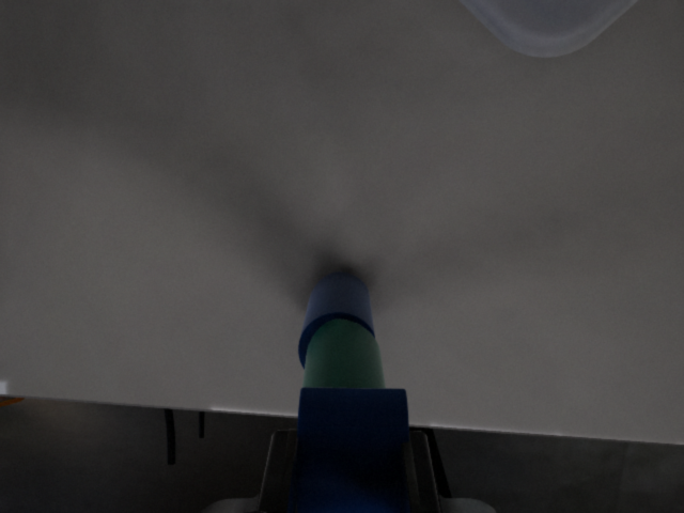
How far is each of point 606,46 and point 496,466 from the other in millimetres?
1122

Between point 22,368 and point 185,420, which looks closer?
point 22,368

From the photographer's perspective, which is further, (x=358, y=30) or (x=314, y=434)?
(x=358, y=30)

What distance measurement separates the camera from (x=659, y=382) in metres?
0.332

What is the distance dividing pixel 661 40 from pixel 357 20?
128 mm

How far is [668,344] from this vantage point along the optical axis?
0.328 m

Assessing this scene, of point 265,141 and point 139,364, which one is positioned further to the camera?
point 139,364

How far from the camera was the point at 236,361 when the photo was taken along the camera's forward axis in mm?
330

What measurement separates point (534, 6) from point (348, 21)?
9.2cm

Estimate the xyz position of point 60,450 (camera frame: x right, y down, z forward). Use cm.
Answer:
(-51.5, 35.5, 128.9)

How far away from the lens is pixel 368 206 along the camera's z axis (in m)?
0.312

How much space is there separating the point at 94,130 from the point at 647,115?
0.238m

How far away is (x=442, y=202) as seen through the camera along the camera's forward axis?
0.312m

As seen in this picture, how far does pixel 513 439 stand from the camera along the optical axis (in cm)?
128.5

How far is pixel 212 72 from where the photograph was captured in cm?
29.9

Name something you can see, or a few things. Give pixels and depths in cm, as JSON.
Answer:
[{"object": "blue toy cylinder", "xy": [328, 291], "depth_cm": 29.0}]

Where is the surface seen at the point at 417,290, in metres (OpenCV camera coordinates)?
(0.034, 0.015, 0.322)

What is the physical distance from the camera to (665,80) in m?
0.300
